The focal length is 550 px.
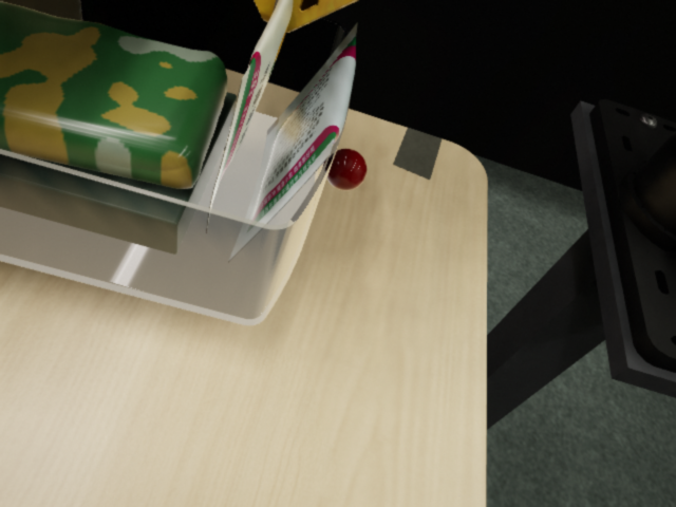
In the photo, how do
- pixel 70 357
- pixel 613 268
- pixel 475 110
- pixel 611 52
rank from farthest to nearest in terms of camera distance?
1. pixel 475 110
2. pixel 611 52
3. pixel 613 268
4. pixel 70 357

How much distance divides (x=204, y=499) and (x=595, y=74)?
3.659 ft

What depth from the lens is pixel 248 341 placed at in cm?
22.4

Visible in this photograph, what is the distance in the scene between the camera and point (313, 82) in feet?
0.77

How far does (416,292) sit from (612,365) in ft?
0.32

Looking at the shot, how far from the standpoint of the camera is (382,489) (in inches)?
7.94

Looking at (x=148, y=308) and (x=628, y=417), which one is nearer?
(x=148, y=308)

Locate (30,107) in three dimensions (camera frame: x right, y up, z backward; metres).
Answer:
(-0.101, 0.048, -0.180)

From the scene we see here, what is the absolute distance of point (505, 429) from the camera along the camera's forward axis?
0.98 m

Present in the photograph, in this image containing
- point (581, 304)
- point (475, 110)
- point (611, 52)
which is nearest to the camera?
point (581, 304)

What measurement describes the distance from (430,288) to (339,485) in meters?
0.10

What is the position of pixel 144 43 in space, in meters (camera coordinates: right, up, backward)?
(-0.076, 0.082, -0.214)

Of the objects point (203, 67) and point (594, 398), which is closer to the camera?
point (203, 67)

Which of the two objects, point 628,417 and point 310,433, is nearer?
point 310,433

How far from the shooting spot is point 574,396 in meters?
1.06

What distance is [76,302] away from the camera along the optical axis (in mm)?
216

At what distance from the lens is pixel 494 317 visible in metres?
1.13

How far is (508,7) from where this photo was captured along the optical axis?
97.7 cm

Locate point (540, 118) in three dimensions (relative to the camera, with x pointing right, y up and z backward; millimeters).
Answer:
(424, 282, -1153)

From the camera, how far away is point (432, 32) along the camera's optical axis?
107.5 cm

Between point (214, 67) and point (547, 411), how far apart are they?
98.8 cm

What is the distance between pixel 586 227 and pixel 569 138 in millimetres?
298

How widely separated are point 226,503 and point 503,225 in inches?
47.43
